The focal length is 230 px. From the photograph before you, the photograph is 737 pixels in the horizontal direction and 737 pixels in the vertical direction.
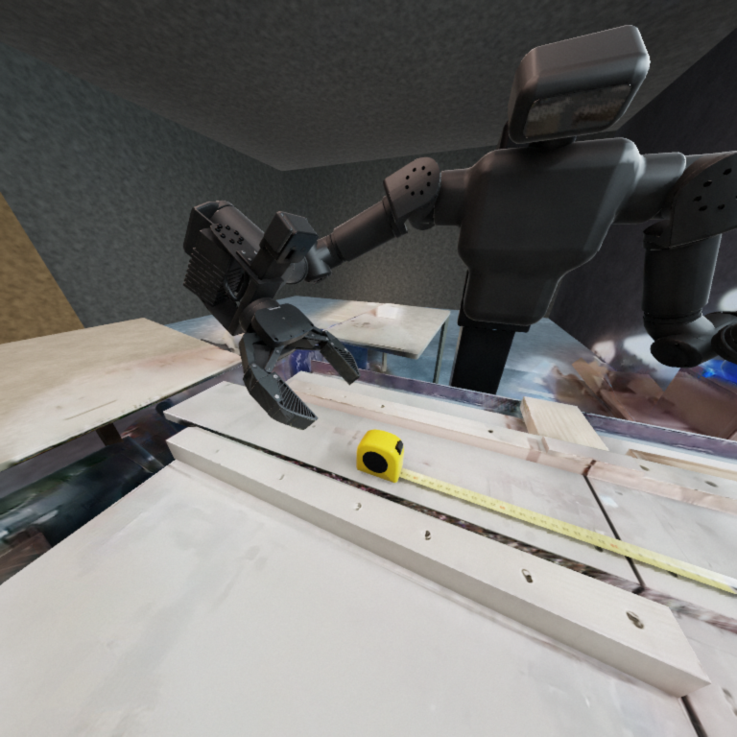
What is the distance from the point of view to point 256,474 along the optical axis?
28.2cm

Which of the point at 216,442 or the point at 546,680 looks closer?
the point at 546,680

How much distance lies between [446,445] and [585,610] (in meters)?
0.197

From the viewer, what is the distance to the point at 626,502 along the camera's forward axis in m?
0.279

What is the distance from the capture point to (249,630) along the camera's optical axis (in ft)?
0.626

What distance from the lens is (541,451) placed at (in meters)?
0.323

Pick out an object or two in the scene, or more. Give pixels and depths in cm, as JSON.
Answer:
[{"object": "yellow tape measure", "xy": [373, 450], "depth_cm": 28.3}]

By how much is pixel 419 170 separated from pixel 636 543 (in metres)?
0.637

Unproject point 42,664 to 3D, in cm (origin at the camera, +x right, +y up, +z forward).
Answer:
(-24.4, -22.2, 17.3)

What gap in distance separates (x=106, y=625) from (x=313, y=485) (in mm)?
188

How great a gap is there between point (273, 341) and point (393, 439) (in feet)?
0.610

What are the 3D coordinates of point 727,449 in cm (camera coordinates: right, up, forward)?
(60.3, -13.6, 38.7)

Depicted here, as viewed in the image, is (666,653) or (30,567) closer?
(666,653)

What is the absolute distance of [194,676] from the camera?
17.0 centimetres

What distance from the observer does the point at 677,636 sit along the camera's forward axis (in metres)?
0.167

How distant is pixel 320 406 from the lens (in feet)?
1.456

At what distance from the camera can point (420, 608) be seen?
204mm

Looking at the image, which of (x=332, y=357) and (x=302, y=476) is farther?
(x=332, y=357)
